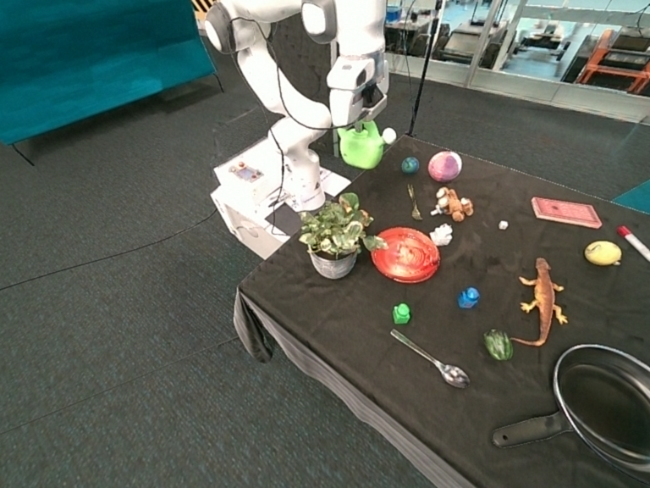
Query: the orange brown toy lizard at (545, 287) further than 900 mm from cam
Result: no
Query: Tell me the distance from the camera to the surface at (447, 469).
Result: The camera is separated from the surface at (447, 469) by 515 mm.
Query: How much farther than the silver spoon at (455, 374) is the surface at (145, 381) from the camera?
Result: The depth offset of the surface at (145, 381) relative to the silver spoon at (455, 374) is 550 mm.
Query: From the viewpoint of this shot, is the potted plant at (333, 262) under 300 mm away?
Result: no
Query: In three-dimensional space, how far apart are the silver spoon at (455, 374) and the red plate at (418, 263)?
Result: The 3D distance between the silver spoon at (455, 374) and the red plate at (418, 263) comes to 295 mm.
